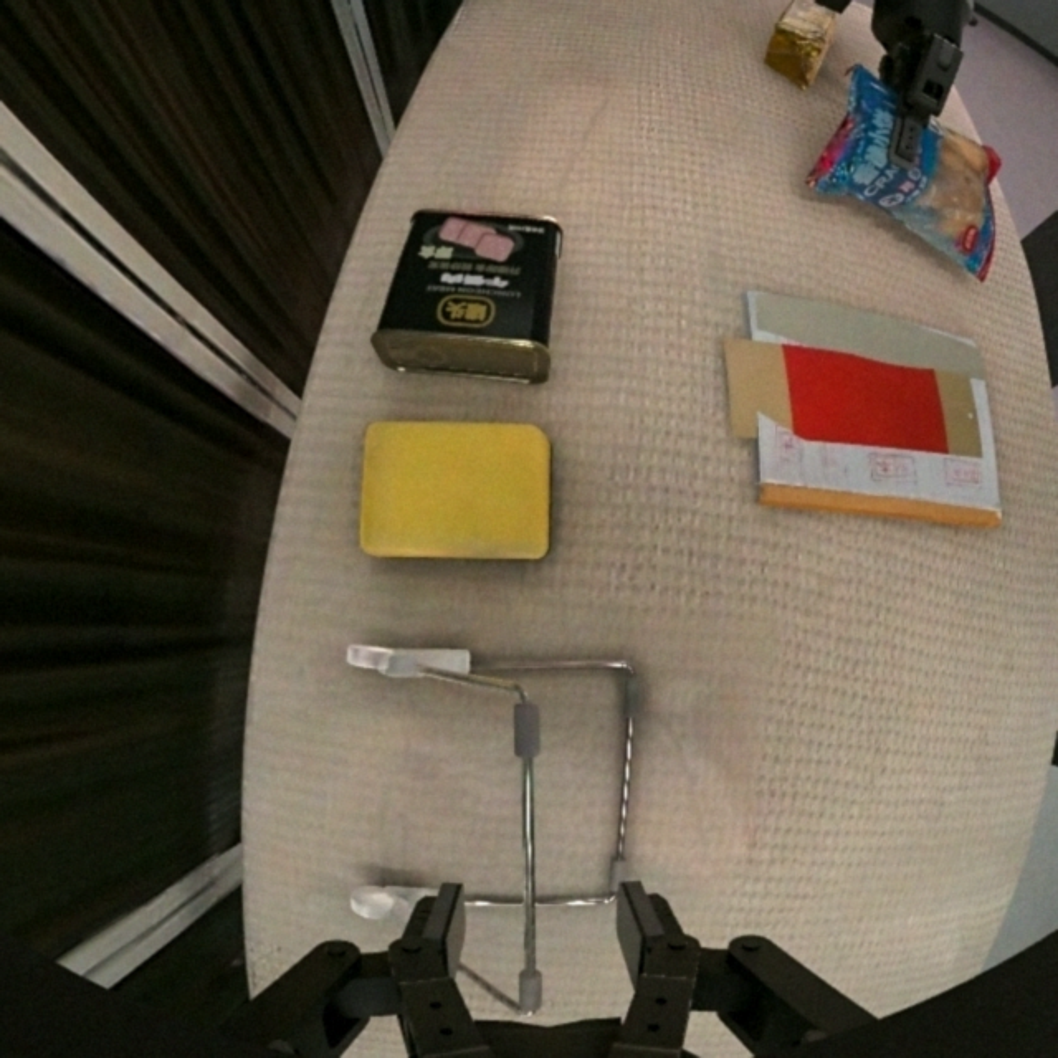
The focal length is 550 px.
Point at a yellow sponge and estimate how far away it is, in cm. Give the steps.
Pixel: (491, 486)
Edge pixels: (362, 489), (552, 491)
Apparent span = √((552 - 362)² + (491 - 489)²) = 190 px
True span ≈ 9.7 cm
Depth = focal length · true span / apparent span = 550 · 9.7 / 190 = 28.1 cm
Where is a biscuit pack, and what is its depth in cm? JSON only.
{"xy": [784, 53], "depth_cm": 33.3}
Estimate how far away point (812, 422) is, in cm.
30.0
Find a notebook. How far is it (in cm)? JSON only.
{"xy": [815, 475], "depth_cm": 29.6}
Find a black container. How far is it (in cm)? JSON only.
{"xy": [443, 305], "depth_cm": 26.5}
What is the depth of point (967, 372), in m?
0.307
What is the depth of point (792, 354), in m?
0.306
